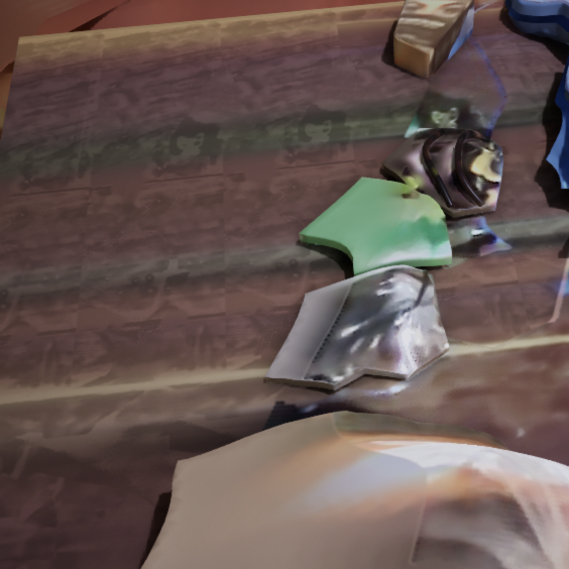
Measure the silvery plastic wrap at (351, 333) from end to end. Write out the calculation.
True span ≈ 12.4 cm
Opposite edges: (278, 352), (437, 312)
Span in pixels = √((437 - 278)² + (352 - 312)²) = 164 px
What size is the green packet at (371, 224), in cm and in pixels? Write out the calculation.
True span ≈ 11.9 cm
Opposite edges: (298, 234), (444, 215)
Span in pixels = √((444 - 298)² + (234 - 215)²) = 147 px
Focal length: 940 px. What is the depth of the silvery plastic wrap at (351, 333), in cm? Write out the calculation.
Depth = focal length × true span / span in pixels = 940 × 12.4 / 164 = 71.1 cm
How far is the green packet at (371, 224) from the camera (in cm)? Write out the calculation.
Depth = focal length × true span / span in pixels = 940 × 11.9 / 147 = 76.1 cm
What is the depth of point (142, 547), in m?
0.62
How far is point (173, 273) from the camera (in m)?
0.76
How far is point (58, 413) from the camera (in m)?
0.68
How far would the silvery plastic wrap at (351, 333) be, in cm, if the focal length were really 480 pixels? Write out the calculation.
Depth = focal length × true span / span in pixels = 480 × 12.4 / 164 = 36.3 cm
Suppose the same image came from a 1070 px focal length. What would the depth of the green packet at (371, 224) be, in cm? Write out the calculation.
Depth = focal length × true span / span in pixels = 1070 × 11.9 / 147 = 86.6 cm
